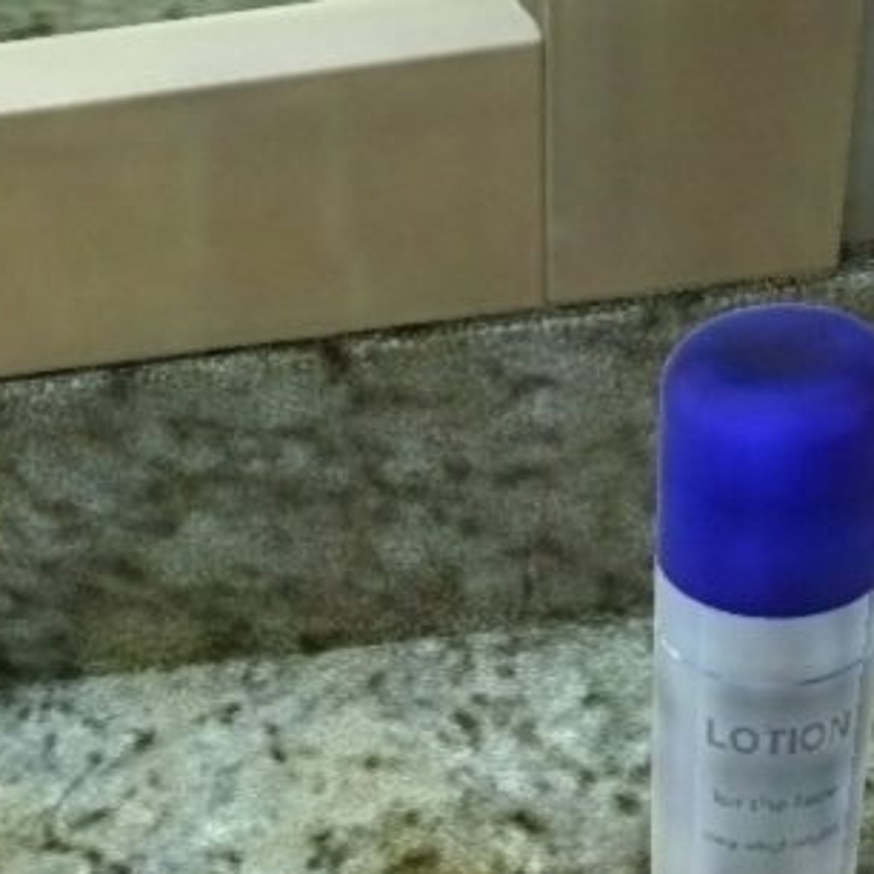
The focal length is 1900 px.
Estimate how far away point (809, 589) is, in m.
0.288
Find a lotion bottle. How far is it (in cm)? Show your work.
Position in the image: (781, 858)
Edges: (651, 760), (865, 776)
Size in the image = √((865 − 651)² + (776 − 760)²) = 215 px
Real size ≈ 3.5 cm
Distance = focal length × real size / size in the image = 1900 × 3.5 / 215 = 30.9 cm
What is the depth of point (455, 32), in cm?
35.1
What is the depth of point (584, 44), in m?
0.349
